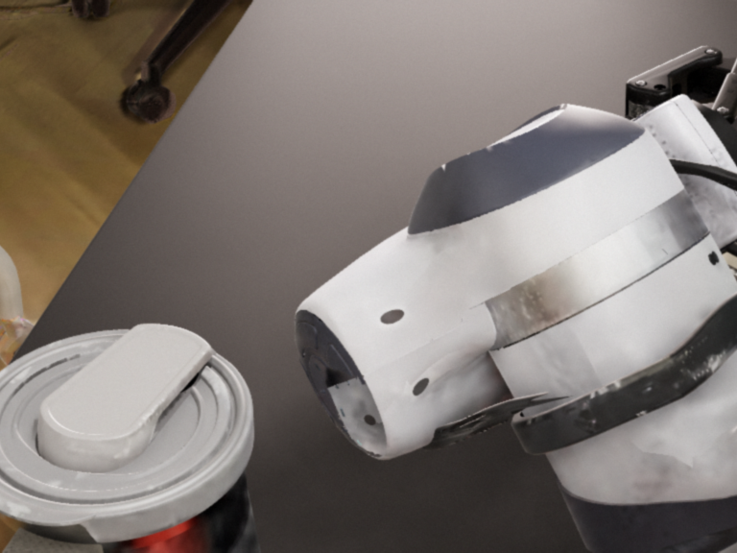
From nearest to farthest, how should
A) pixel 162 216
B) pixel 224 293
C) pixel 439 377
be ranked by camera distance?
pixel 439 377 → pixel 224 293 → pixel 162 216

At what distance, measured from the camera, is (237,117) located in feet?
3.716

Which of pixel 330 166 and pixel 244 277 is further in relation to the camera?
pixel 330 166

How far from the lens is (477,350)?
667 mm

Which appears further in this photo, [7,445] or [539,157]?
[539,157]

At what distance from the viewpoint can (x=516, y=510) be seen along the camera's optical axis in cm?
81.8

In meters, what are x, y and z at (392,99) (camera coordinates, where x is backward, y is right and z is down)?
(-1.145, 0.016, -0.116)

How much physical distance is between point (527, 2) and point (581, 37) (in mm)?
66

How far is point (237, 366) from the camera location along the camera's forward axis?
916 millimetres

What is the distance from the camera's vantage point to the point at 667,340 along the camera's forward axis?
0.630m

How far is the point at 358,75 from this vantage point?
1.174 metres

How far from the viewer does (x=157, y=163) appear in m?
1.089

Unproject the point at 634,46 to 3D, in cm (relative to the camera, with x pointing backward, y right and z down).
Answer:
(-119.2, 18.1, -15.6)

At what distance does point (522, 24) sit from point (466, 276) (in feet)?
1.983

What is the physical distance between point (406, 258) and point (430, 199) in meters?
0.025

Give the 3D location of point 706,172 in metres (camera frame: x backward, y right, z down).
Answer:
(-0.707, 0.136, -0.042)

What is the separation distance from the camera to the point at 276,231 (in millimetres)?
1020

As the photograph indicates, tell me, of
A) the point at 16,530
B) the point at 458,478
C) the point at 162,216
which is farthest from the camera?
the point at 162,216

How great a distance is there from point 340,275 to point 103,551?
0.246 meters

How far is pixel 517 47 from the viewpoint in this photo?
119.8cm

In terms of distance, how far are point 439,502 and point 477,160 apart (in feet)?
0.743

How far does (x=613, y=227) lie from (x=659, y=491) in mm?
96

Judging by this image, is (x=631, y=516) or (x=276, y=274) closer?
(x=631, y=516)
